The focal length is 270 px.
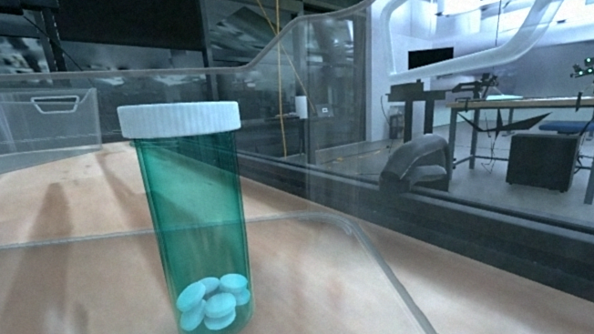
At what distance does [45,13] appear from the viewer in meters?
1.01

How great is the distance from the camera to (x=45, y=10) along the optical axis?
1.01m

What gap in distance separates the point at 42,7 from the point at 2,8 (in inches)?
4.04

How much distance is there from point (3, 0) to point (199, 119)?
1.43 metres

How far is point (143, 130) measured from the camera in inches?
2.22

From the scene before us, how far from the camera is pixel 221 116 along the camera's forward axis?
0.06m

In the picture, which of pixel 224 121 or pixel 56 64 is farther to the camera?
pixel 56 64

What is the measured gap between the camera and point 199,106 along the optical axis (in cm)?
5.8

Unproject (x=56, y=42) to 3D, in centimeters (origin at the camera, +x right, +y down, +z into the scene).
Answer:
(-93.3, -46.7, 104.1)

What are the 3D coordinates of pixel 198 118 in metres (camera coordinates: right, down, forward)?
(-0.023, -0.010, 0.058)

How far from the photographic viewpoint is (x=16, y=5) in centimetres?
95.5

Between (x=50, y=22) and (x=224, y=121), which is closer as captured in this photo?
(x=224, y=121)

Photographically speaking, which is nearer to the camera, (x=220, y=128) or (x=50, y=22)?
(x=220, y=128)

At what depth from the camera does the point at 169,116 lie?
0.06m

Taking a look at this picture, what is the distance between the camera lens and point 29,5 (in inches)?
38.65

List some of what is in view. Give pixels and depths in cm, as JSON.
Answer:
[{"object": "teal medicine bottle", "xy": [191, 239], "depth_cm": 6.4}]
